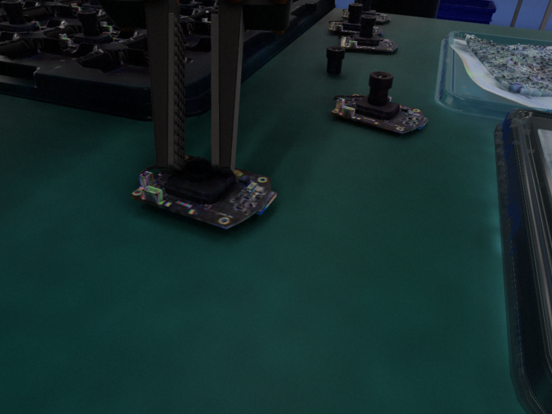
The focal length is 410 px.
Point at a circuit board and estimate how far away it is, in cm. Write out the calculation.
Location: (232, 191)
Endpoints: (141, 172), (266, 208)
Size in the image = sqrt((266 - 141)^2 + (208 - 172)^2) = 130 px
True size ≈ 5.7 cm
Distance = focal length * true size / size in the image = 410 * 5.7 / 130 = 18.0 cm
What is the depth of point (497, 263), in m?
0.160
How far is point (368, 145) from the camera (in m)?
0.235
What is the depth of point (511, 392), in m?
0.117
